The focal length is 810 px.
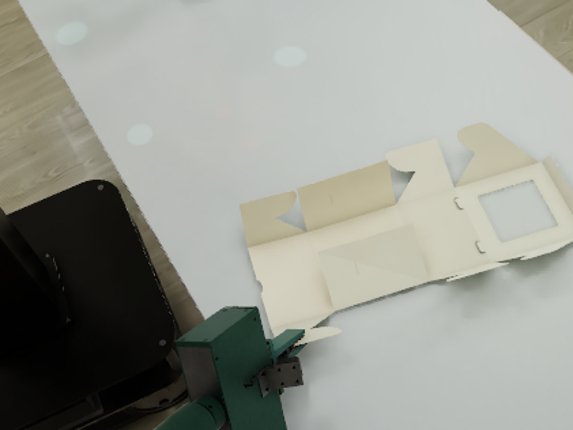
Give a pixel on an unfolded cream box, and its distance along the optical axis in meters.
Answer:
[355, 255], 0.971 meters

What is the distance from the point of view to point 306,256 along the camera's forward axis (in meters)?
1.028

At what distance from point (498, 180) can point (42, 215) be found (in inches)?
39.38

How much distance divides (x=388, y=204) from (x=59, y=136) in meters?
1.507

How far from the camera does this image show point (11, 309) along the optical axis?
1.435 metres

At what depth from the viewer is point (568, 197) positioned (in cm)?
101.8

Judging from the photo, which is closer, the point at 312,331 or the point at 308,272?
the point at 312,331

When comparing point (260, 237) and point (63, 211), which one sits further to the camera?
point (63, 211)

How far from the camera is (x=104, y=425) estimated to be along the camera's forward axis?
179.2cm

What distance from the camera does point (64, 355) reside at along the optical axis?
1.490m

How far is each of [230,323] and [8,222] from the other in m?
0.768

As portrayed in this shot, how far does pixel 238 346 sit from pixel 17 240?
0.764m

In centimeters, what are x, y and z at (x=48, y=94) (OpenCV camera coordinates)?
(-70.9, -35.8, 241.9)

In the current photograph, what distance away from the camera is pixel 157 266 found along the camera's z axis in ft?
6.676

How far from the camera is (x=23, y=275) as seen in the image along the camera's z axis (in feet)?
4.544

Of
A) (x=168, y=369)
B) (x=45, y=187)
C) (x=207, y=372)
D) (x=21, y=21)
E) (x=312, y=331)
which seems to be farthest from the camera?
(x=21, y=21)

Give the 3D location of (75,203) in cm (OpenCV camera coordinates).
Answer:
(-43.8, -2.4, 168.5)

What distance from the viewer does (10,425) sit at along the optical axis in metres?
1.427
